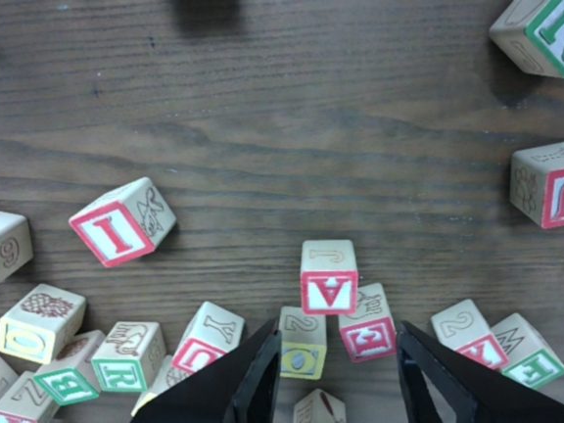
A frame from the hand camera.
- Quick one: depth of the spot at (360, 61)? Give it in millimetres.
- about 154 millimeters
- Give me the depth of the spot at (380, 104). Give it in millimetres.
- about 161 millimeters
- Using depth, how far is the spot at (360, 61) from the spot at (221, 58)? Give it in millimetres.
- about 65 millimeters
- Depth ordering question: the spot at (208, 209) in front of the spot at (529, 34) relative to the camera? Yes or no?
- no
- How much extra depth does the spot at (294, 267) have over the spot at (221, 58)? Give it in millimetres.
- about 49 millimeters
